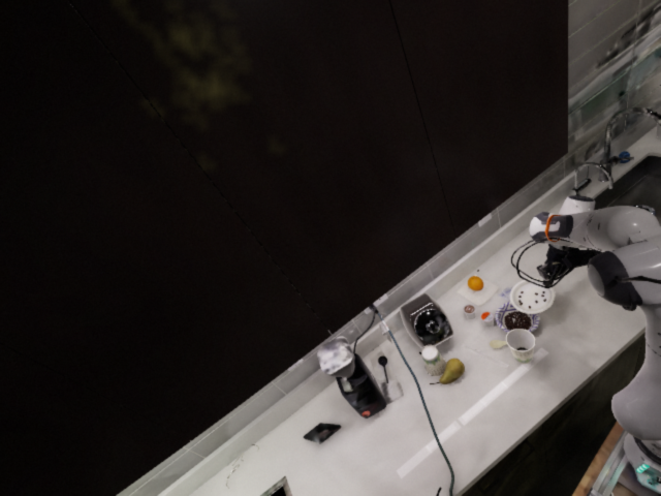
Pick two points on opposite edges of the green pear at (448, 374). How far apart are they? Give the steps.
Real size: about 11.5 cm
Edge pixels: (440, 383), (461, 361)
Size in pixels = sqrt((461 - 440)^2 + (383 - 361)^2) = 30 px
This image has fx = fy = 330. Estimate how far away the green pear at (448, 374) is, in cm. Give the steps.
Distance = focal length * real size / size in pixels = 330 * 11.5 / 30 = 126.5 cm
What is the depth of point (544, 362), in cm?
116.2
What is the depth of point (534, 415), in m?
1.068
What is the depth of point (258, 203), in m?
0.633
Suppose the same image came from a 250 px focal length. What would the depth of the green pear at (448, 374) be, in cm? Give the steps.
Distance = focal length * real size / size in pixels = 250 * 11.5 / 30 = 95.8 cm
